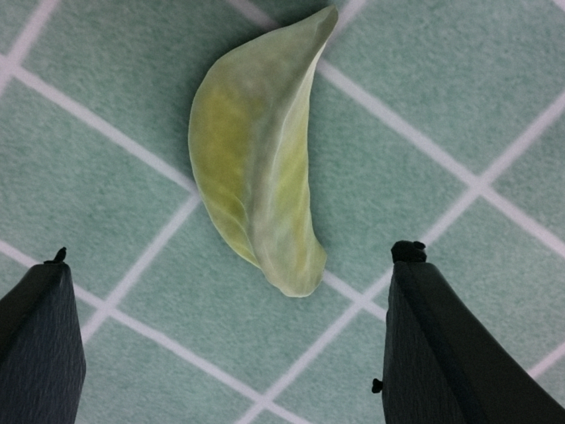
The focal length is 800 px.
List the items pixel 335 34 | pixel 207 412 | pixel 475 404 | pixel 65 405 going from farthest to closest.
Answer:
1. pixel 207 412
2. pixel 335 34
3. pixel 65 405
4. pixel 475 404

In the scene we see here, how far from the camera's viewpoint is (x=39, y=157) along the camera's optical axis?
0.559 ft

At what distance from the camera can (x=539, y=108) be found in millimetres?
167

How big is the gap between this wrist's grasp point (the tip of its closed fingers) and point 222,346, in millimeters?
78

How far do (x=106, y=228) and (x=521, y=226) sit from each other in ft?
0.30

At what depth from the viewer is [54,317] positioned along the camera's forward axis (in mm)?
105

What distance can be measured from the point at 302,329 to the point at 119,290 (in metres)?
0.04

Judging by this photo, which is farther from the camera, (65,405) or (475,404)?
(65,405)

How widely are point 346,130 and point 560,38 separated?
4.6 cm

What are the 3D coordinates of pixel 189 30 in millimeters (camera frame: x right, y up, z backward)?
(-18, 36, -158)

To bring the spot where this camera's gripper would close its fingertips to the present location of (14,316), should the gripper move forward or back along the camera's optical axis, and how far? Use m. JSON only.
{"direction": "back", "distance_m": 0.022}

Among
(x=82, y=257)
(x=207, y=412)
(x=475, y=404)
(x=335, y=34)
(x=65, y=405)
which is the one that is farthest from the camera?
(x=207, y=412)

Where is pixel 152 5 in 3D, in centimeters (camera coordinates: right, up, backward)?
(-2.5, 4.0, -15.5)

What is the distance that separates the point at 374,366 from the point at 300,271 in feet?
0.16

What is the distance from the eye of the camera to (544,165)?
173 mm

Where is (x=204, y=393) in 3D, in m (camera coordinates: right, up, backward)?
(-0.020, -0.046, -0.202)

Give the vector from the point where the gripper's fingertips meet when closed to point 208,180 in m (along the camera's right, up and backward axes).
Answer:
(-0.007, 0.020, -0.035)

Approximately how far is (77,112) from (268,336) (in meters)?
0.07

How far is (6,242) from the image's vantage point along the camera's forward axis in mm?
180

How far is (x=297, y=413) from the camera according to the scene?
0.20 metres

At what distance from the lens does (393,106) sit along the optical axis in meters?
0.17

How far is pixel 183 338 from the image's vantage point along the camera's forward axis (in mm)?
194

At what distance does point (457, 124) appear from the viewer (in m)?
0.17

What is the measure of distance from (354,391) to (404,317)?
10.4 cm

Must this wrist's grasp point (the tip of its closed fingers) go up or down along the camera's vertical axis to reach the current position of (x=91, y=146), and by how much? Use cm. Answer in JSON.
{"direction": "up", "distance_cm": 2.8}

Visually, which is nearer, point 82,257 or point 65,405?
point 65,405
